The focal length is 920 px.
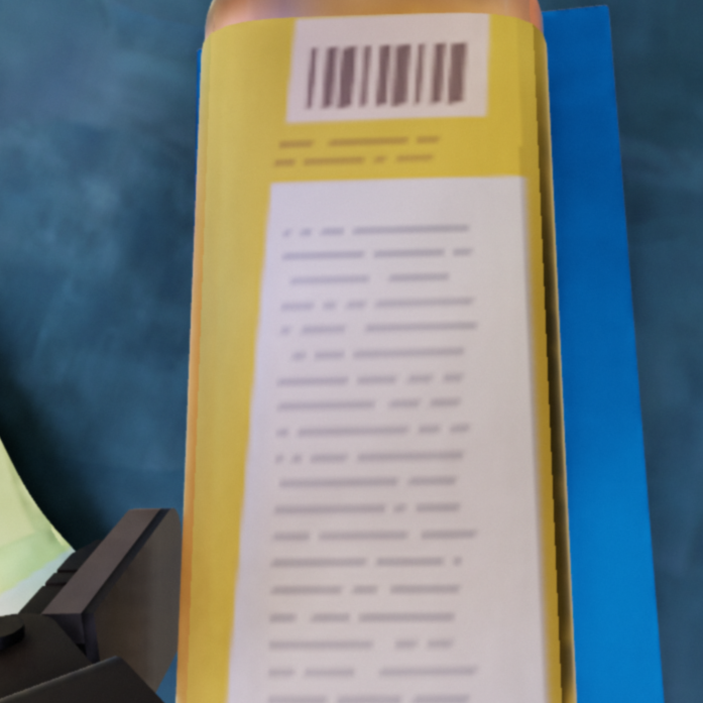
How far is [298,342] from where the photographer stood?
0.429ft

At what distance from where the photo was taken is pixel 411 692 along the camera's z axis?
0.12 meters

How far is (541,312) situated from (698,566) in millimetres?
119

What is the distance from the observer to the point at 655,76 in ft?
0.81

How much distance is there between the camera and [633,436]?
7.11 inches

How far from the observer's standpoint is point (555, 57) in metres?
0.20

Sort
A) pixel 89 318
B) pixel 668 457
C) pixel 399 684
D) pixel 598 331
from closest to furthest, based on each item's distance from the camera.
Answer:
pixel 399 684 → pixel 598 331 → pixel 668 457 → pixel 89 318

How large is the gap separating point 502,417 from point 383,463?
1.8cm

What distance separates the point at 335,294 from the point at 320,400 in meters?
0.02

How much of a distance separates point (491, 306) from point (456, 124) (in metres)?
0.03

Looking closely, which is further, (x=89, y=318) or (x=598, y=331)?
(x=89, y=318)

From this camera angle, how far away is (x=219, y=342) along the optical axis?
0.13 metres

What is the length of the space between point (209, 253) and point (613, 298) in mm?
89

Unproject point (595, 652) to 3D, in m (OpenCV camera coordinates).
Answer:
(0.046, 0.056, 0.173)

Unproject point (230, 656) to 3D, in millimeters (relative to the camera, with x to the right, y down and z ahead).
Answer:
(-16, 41, 123)

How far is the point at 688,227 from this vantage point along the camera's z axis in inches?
9.40

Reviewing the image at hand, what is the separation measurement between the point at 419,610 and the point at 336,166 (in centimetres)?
6.4

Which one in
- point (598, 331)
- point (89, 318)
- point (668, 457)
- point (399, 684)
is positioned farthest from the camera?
point (89, 318)

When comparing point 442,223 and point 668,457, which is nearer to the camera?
point 442,223

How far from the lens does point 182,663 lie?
128 millimetres

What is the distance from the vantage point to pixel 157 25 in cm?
26.5

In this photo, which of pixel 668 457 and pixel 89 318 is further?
pixel 89 318

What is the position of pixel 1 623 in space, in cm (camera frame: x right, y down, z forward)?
(-4.0, 3.1, 10.5)
